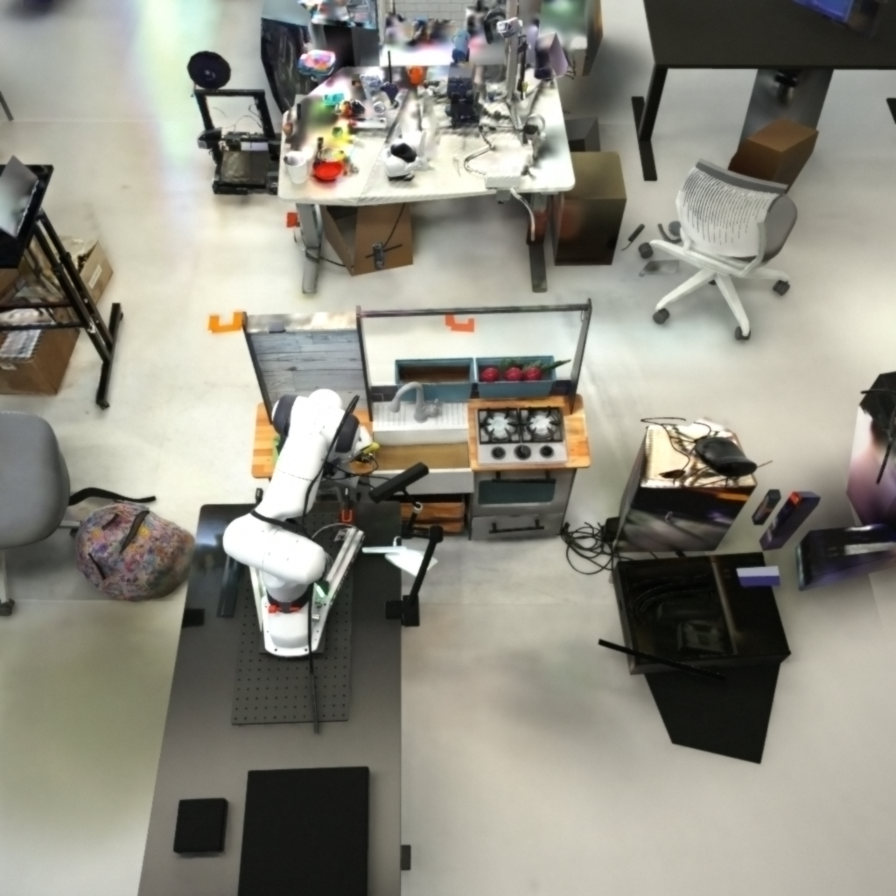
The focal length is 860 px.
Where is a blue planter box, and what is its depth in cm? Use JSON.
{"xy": [456, 374], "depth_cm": 287.0}
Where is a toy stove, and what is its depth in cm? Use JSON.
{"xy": [493, 436], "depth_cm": 284.9}
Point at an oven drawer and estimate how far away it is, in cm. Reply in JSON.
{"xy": [515, 527], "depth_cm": 319.0}
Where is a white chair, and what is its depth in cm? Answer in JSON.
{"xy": [721, 227], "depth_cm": 335.3}
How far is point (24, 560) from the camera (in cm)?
325.5
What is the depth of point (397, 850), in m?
2.073
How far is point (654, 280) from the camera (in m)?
3.980
